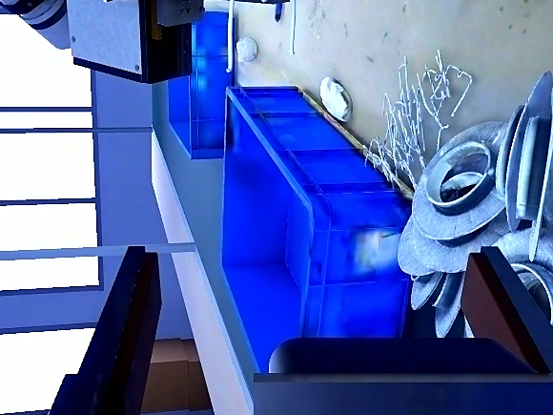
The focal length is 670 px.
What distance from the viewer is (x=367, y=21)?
943mm

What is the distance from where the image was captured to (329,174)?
854 mm

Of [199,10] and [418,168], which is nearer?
[199,10]

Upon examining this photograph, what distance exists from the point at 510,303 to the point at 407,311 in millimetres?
739

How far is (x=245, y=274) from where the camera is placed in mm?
1320

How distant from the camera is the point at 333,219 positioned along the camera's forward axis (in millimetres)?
753

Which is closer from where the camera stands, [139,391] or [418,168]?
[139,391]

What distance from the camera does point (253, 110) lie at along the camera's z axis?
1098 millimetres

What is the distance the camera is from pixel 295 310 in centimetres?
121.2

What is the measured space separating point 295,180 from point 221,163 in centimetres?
133.0

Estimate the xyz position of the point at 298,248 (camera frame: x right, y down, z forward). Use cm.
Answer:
(4.3, 7.9, 129.5)

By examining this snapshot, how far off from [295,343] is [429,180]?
60.7cm

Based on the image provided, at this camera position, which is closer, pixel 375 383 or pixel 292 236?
pixel 375 383

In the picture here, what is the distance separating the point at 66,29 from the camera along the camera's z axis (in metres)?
0.610

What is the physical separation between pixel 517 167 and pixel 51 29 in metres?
0.416

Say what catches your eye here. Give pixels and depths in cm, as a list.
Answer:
- piled ring (430, 216): 64.2 cm
- bent white wire (231, 38): 37.1 cm

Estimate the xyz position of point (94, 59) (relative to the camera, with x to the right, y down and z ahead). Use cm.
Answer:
(-13.1, -10.7, 48.3)

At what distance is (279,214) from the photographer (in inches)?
52.48
